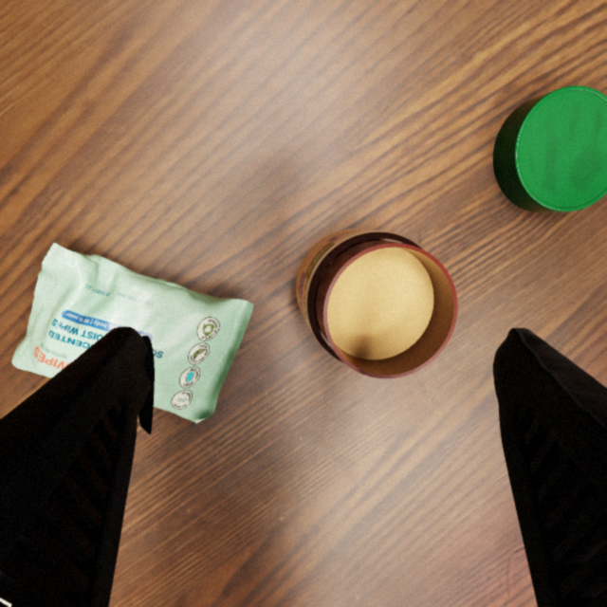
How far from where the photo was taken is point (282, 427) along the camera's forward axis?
28.8 centimetres

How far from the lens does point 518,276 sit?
11.37 inches

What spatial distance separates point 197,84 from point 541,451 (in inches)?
9.39

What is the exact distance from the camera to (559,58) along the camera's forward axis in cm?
26.7

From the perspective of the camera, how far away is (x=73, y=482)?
7.6 centimetres

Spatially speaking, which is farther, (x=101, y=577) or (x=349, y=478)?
(x=349, y=478)

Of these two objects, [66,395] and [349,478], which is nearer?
[66,395]

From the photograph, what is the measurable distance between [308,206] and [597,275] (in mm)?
192

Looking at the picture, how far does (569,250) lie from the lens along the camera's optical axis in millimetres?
290

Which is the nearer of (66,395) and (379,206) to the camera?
(66,395)

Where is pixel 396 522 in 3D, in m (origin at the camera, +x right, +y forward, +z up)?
(0.063, 0.311, -0.148)

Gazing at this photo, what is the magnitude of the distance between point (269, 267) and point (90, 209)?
0.10 metres

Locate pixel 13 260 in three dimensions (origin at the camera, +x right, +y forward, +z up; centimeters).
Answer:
(-15.8, 25.2, 2.4)

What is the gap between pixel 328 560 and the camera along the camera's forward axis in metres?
0.31

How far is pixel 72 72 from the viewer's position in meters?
0.24

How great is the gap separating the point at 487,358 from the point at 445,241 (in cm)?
8.2

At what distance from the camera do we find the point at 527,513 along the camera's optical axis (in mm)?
90
